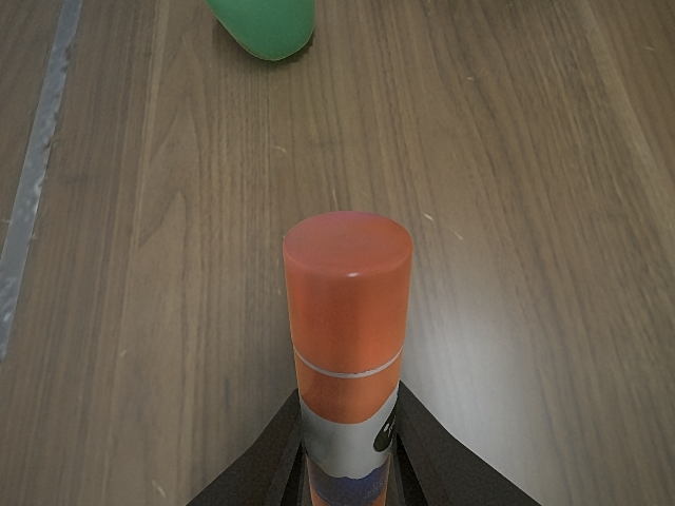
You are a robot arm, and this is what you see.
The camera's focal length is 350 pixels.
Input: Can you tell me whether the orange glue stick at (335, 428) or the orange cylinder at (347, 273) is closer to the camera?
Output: the orange cylinder
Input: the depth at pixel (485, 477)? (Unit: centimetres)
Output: 5.9 cm
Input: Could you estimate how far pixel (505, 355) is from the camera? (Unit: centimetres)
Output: 15.8 cm
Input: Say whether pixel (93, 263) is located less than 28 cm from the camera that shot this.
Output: yes
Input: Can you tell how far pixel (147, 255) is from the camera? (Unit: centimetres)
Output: 19.7 cm
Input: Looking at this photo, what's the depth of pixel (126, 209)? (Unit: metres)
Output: 0.209 m
